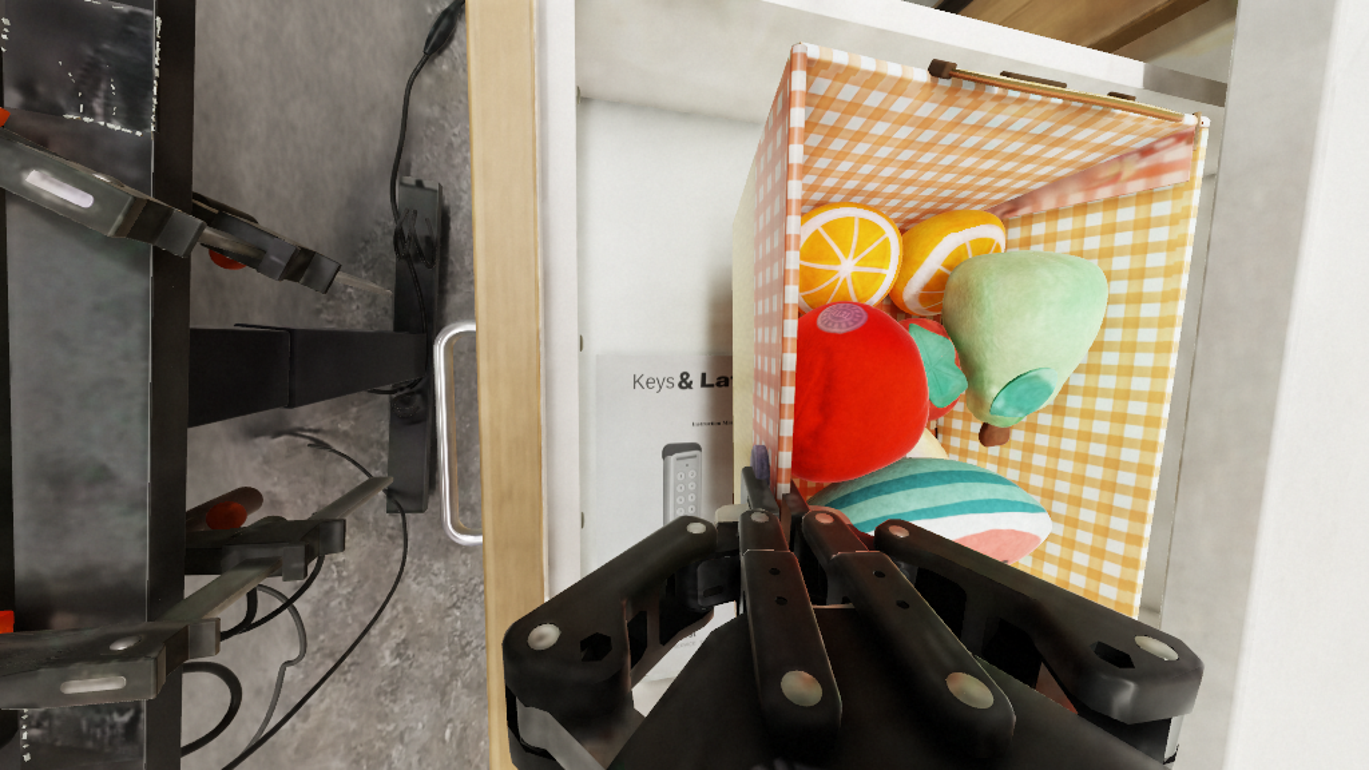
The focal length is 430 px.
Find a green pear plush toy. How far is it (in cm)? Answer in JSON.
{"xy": [991, 320], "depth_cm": 18.2}
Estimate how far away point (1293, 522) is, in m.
0.189
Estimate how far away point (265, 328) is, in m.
0.416
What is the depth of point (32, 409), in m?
0.184
